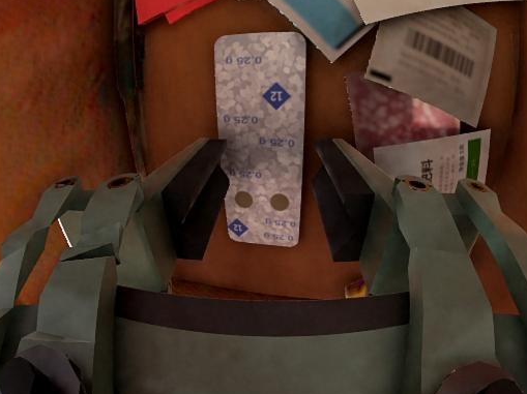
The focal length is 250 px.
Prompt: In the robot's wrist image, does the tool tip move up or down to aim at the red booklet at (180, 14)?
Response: up

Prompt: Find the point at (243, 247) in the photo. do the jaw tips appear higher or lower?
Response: higher

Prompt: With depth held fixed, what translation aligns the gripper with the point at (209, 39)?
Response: left by 0.027 metres / up by 0.055 metres

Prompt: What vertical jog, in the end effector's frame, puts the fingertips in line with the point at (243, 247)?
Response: down by 0.058 metres

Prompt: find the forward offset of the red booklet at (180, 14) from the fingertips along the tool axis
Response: around 0.015 metres

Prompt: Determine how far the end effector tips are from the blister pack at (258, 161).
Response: around 0.010 metres

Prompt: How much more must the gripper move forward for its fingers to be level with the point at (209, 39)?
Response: around 0.015 metres

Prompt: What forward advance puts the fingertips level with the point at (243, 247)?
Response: around 0.014 metres

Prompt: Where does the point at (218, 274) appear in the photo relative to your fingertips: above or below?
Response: below

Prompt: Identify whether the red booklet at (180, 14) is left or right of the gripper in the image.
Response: left

